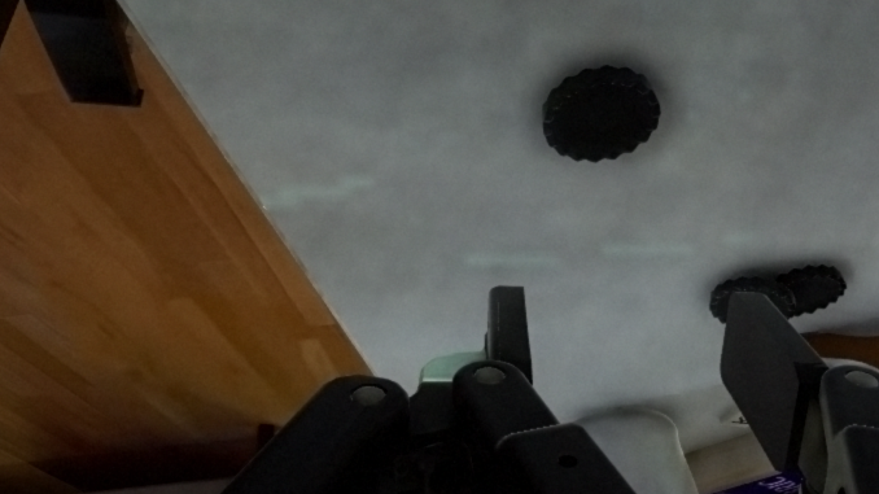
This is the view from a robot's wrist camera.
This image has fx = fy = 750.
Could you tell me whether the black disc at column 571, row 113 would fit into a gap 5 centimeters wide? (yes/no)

Yes

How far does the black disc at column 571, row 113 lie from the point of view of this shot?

20.3 centimeters

